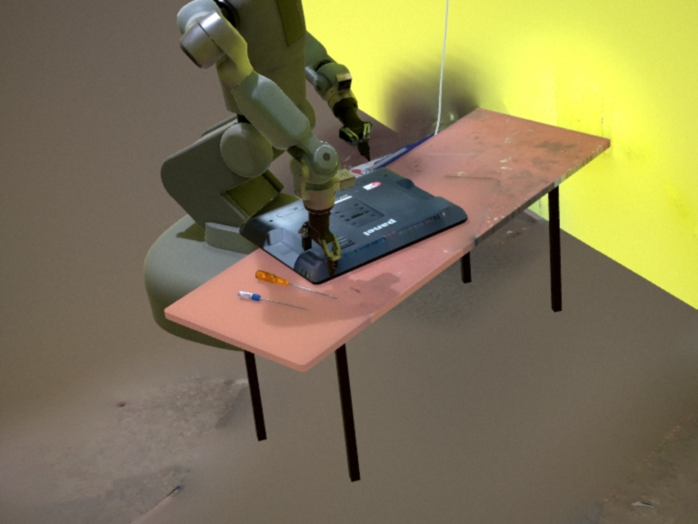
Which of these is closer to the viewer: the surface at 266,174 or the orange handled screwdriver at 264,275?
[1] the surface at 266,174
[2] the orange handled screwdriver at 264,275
[2] the orange handled screwdriver at 264,275
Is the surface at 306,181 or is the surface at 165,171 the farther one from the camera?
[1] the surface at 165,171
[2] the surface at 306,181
[1] the surface at 165,171
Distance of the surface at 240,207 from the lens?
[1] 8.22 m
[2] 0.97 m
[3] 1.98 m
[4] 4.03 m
[4] 4.03 m
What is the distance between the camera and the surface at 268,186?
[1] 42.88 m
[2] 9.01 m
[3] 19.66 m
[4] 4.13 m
[4] 4.13 m
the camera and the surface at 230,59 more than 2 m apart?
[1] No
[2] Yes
[2] Yes
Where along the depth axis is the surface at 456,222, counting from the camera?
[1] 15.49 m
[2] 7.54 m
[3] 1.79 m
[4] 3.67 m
[4] 3.67 m
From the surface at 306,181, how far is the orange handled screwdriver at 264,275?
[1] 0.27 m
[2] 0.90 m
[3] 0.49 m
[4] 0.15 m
[1] 0.27 m
